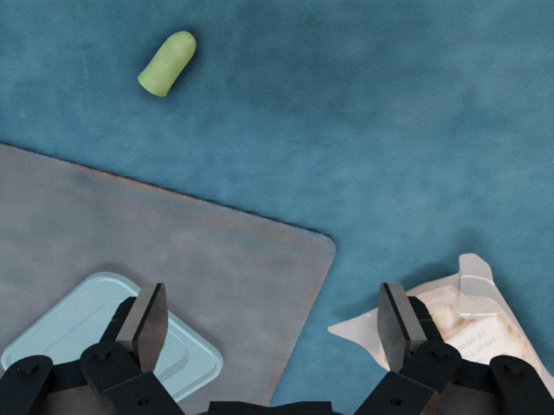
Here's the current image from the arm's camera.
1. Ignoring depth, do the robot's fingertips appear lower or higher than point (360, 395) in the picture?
In the picture, the robot's fingertips appear higher than point (360, 395).
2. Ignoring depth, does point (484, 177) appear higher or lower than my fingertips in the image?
In the image, point (484, 177) appears higher than the fingertips.
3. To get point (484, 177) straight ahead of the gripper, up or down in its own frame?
Move up.
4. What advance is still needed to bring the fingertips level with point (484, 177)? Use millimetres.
Point (484, 177) is 99 mm ahead.
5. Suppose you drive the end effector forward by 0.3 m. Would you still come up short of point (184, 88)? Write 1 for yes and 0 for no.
0
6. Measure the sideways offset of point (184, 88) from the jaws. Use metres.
From here, 0.048 m to the left.
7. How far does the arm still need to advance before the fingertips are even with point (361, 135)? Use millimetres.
About 99 mm, forward only.
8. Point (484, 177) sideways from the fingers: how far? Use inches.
Should be 4.7 in to the right.
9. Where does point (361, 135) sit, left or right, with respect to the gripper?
Going by the photo, right.
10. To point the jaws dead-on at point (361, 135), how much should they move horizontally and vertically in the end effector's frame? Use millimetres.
Go 48 mm to the right and 41 mm up.
